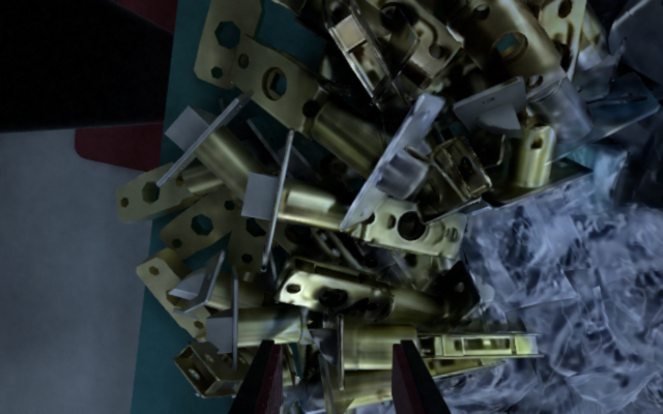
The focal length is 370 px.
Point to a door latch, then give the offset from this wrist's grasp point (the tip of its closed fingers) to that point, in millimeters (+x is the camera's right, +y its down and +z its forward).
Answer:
(495,100), offset (64, -104, 9)

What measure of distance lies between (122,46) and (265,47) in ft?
1.39

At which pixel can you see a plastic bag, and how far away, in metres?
(607, 368), 0.194 metres

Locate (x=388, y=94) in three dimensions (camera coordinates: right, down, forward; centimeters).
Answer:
(2.1, -4.1, 13.3)

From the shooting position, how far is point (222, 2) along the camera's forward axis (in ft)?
0.59

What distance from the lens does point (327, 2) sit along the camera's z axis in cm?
12.6

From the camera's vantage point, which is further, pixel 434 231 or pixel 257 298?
pixel 257 298

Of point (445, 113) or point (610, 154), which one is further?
point (610, 154)

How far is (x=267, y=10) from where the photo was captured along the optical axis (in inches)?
7.76

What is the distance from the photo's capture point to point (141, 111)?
55.7 cm

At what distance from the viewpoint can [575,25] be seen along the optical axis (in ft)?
0.48

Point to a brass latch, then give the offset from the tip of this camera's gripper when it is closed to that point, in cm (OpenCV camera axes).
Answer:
(370, 341), offset (1.4, -0.4, 1.8)

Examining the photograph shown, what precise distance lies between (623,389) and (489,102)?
0.588 ft

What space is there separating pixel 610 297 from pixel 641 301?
1.4 cm

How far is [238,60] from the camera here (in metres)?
0.16

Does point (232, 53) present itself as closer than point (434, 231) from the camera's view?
No

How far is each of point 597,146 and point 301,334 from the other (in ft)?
0.64

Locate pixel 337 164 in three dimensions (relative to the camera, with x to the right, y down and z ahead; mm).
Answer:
(3, -21, 181)

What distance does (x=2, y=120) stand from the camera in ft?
1.05

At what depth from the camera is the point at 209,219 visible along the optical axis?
22.5 centimetres
